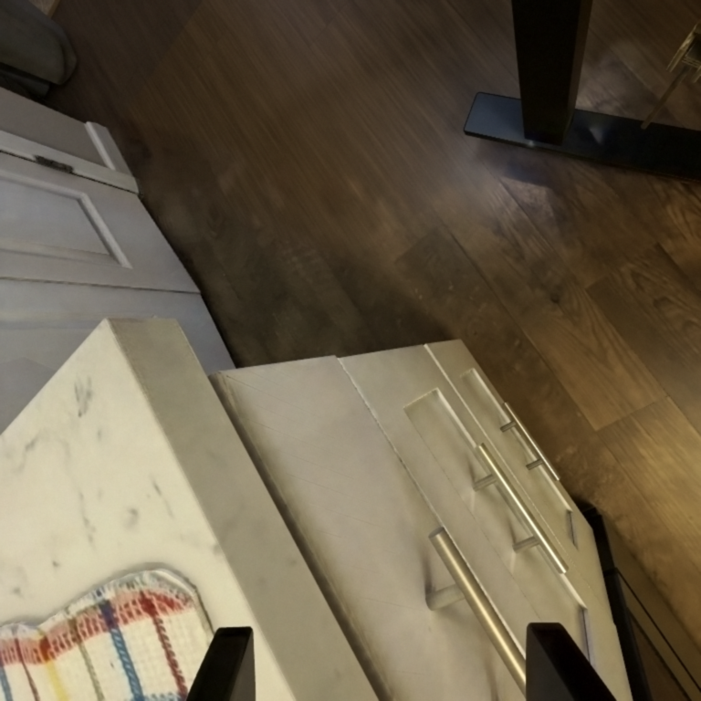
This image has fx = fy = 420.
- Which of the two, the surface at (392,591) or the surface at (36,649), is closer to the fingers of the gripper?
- the surface at (392,591)
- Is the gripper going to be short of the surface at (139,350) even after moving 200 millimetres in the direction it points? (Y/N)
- N
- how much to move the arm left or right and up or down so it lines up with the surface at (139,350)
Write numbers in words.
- left by one hundred two millimetres / up by sixty-four millimetres
